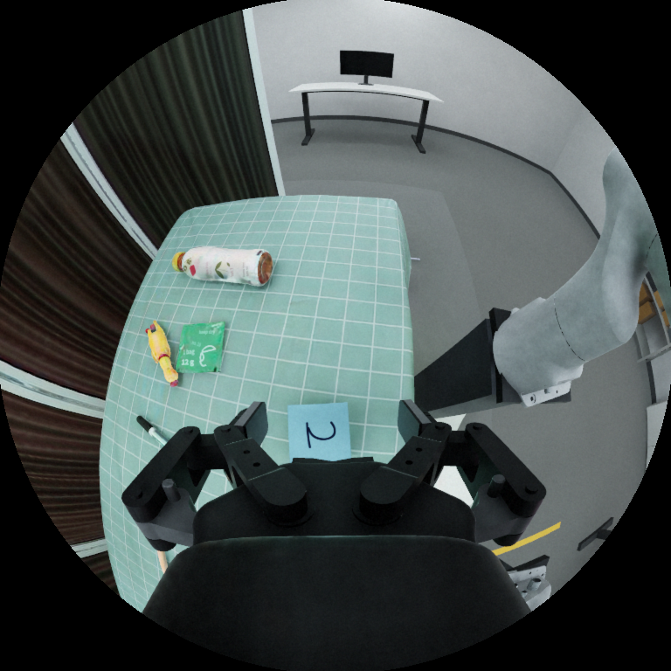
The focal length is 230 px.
At what distance from the camera does the yellow rubber chicken at column 157, row 338 appear (cm)? Tell me briefly.
It's about 32.5 cm away.
If I'm looking through this camera, how far away is the surface at column 588, row 353 (cm)? Tell me briefly.
It's roughly 16.2 cm from the lens.
depth from camera for the green packet at column 193, row 338
Measure in cm. Tell me briefly.
Maybe 35.2 cm.
How far into the scene is the surface at column 299, row 564, counting from the camera (cm)? Tell me briefly.
1.8 cm.
Now determine: the surface at column 339, row 266 or the surface at column 179, row 474, which is farther from the camera? Tell me briefly.
The surface at column 339, row 266, I'd say.
Could you figure out which of the surface at column 300, row 405 and the surface at column 200, row 159 is farther away? Tell me briefly.
My answer is the surface at column 200, row 159.
